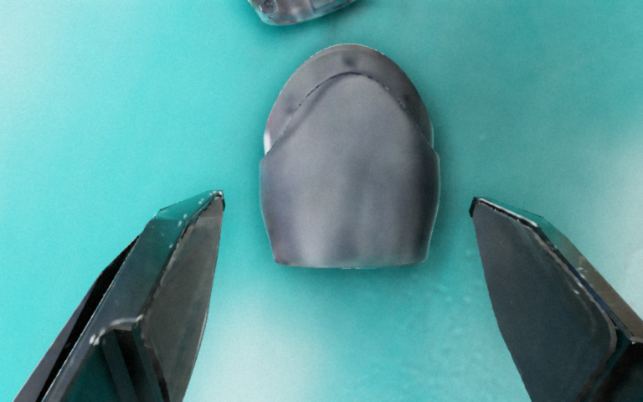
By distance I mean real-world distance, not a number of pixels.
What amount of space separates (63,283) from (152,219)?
71 mm

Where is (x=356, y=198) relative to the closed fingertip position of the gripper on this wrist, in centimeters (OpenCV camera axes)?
(0.2, -0.1, 0.3)

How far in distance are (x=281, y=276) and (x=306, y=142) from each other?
1.74 inches

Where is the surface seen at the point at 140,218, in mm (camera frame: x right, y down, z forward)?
(-56, 5, 125)

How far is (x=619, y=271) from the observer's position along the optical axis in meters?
0.133

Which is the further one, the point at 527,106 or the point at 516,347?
the point at 527,106

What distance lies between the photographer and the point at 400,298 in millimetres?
129

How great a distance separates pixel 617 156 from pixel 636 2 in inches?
2.03

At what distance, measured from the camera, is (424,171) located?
11.3 centimetres

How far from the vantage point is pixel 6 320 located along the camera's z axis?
0.122 metres

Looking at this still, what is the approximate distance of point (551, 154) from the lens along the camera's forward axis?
13.2 centimetres

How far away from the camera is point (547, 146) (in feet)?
0.435

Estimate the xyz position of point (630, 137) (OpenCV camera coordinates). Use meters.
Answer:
(0.101, -0.021, 0.134)

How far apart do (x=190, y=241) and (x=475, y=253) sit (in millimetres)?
93

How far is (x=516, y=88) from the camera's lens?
5.21 inches

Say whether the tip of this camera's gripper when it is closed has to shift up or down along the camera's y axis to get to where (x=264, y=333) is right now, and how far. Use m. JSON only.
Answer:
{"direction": "down", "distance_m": 0.041}

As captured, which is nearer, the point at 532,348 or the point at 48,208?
the point at 532,348

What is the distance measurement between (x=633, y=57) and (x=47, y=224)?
7.65 inches

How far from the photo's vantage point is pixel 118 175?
0.410 ft

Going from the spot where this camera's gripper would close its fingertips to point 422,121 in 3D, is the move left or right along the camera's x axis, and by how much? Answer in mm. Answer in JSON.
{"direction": "right", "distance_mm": 22}

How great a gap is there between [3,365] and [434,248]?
13.6 cm

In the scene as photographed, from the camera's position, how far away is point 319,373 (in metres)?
0.127

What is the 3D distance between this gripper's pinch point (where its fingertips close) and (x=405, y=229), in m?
0.019

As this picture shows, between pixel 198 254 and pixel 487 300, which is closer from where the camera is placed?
pixel 198 254

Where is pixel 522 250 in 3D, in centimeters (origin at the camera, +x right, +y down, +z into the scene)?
(4.0, 1.0, 8.1)
